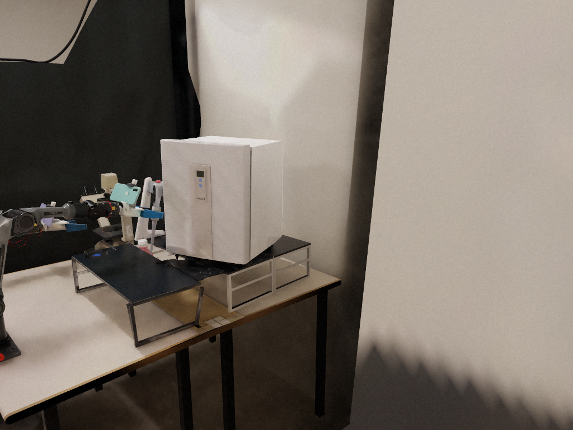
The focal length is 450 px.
[request] Estimate how far from the lens the white incubator located at x=220, y=174 is.
[reply] About 1.60 m
[request] How far would I have to move to get from the white incubator located at x=220, y=174 to the black sheet located at x=192, y=268 in a straight line?
[reply] About 0.39 m
[request] Tell me how far into the scene the black low table located at x=155, y=283 sits, measured from the camera.
[reply] About 1.60 m
[request] Measured from the camera, is the black sheet located at x=192, y=268 farther than the point at x=51, y=413?
[reply] Yes
[request] Estimate the distance from the camera to the point at x=237, y=140.
[reply] About 1.80 m
[request] What depth does the camera see the point at x=225, y=234 at?
[reply] About 1.65 m
